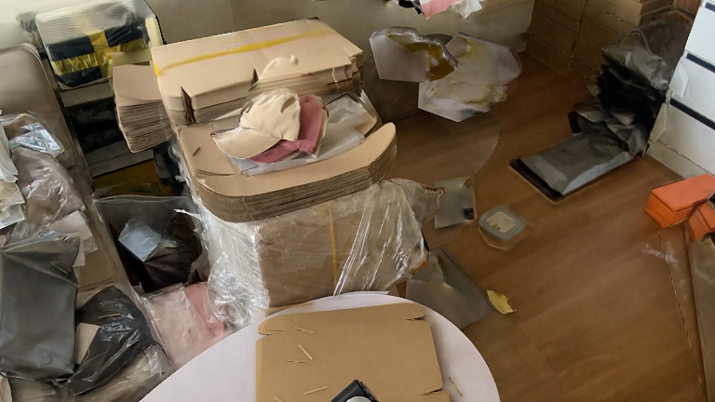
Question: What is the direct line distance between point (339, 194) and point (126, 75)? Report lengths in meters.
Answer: 0.80

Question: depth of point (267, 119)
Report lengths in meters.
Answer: 1.46

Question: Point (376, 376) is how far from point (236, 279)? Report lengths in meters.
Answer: 0.43

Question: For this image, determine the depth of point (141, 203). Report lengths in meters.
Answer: 1.93

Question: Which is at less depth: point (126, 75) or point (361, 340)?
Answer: point (361, 340)

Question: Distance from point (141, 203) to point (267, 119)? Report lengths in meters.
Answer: 0.68

